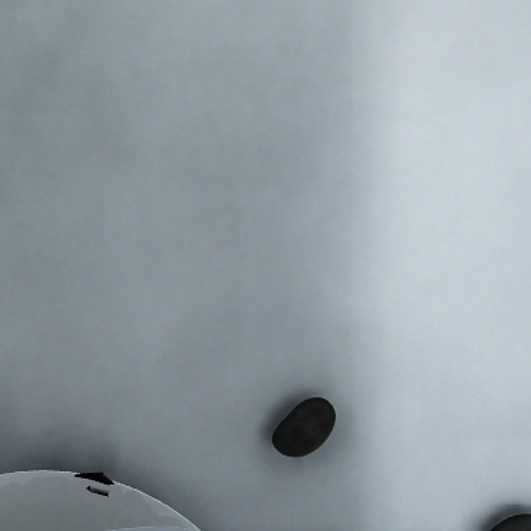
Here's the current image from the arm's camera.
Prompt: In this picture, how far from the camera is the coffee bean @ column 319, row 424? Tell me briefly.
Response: Looks like 211 millimetres.

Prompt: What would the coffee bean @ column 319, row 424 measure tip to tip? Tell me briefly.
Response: About 11 millimetres.

